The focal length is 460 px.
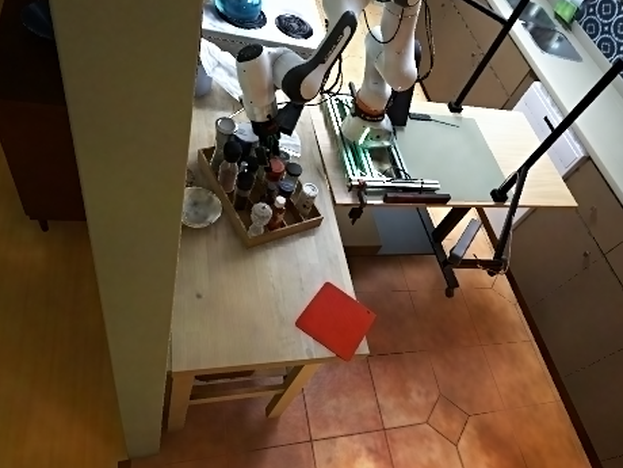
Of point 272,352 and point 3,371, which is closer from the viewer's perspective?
point 272,352

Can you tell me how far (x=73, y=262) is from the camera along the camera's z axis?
2.193m

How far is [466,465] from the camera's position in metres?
2.110

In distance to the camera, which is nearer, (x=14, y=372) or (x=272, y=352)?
(x=272, y=352)

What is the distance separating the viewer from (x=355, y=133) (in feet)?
5.825

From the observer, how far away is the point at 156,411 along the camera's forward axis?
1.324 m

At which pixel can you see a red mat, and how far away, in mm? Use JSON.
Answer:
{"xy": [346, 326], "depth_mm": 1324}

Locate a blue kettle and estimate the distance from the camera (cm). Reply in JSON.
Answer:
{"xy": [243, 10], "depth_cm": 197.7}

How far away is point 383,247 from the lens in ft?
8.723

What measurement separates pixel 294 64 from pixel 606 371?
211.8cm

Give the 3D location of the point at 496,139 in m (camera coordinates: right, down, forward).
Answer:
(0.888, -0.450, 2.177)

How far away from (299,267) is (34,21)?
1.346 metres

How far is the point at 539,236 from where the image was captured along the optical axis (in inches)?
102.37

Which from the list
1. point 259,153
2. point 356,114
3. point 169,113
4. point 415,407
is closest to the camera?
point 169,113

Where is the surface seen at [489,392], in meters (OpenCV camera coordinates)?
(0.957, 0.850, 2.375)

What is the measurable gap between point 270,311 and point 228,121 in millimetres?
565

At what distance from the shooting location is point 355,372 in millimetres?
2241

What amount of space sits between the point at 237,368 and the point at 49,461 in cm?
104.9

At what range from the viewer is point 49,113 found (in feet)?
5.546
